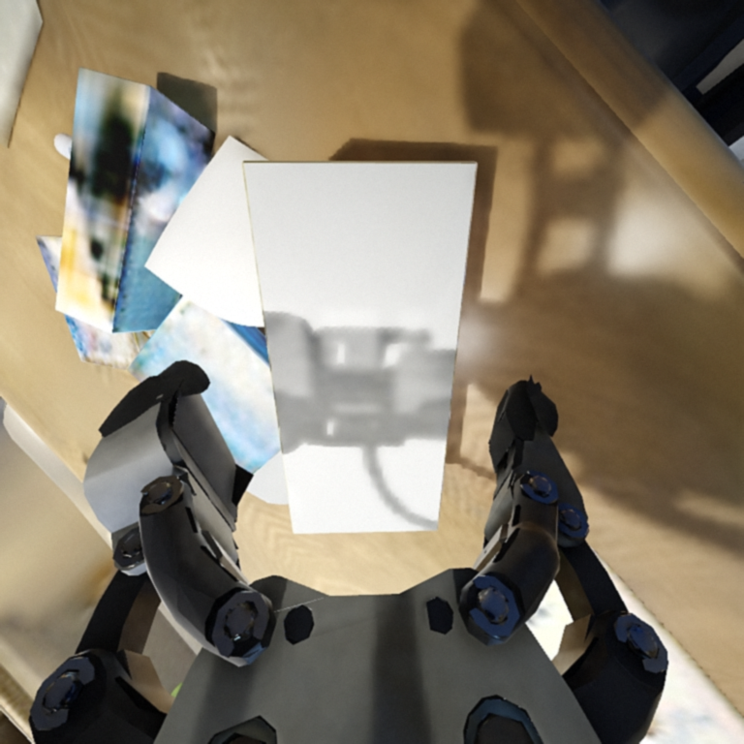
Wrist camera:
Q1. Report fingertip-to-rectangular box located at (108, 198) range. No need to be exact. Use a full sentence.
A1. Measured at the fingertips, my distance to the rectangular box located at (108, 198) is 6 in.

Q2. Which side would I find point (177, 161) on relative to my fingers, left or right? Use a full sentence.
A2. The side of the gripper that point (177, 161) is on is the left.

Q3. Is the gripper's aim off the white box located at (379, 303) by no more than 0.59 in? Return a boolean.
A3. False

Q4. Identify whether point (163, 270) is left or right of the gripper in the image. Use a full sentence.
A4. Measured against the claw, point (163, 270) lies left.

